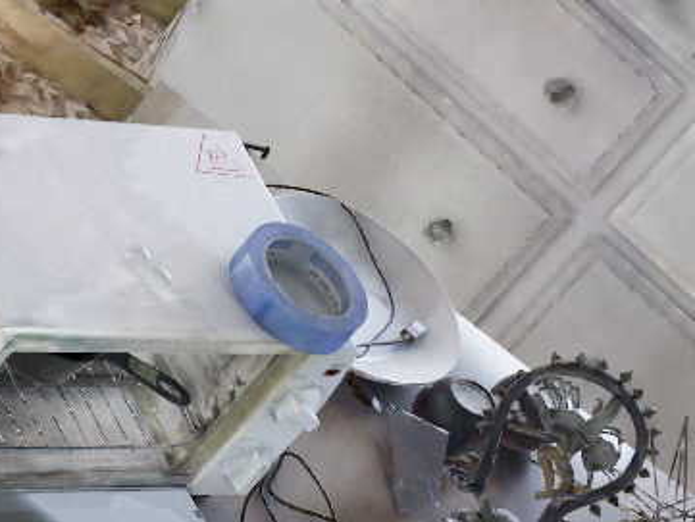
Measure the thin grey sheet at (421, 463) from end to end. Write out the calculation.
Real size ≈ 9.1 cm
Endpoints: (416, 416), (428, 521)
Apparent size = √((428 − 416)² + (521 − 416)²) = 106 px
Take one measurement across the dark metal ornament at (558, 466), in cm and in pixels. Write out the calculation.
Real size ≈ 13.6 cm
Endpoints: (495, 392), (600, 515)
Apparent size = √((600 − 495)² + (515 − 392)²) = 162 px
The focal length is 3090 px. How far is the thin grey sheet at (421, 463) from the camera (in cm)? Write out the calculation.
Depth = focal length × real size ÷ apparent size = 3090 × 9.1 ÷ 106 = 265.3 cm
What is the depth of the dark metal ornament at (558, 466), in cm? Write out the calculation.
Depth = focal length × real size ÷ apparent size = 3090 × 13.6 ÷ 162 = 259.4 cm
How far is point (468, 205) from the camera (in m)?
3.928
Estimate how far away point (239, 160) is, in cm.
240.7
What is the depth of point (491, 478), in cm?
267.8
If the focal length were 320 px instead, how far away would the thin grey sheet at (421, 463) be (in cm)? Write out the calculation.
Depth = focal length × real size ÷ apparent size = 320 × 9.1 ÷ 106 = 27.5 cm
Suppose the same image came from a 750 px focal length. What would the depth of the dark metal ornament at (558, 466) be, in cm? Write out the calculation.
Depth = focal length × real size ÷ apparent size = 750 × 13.6 ÷ 162 = 63.0 cm
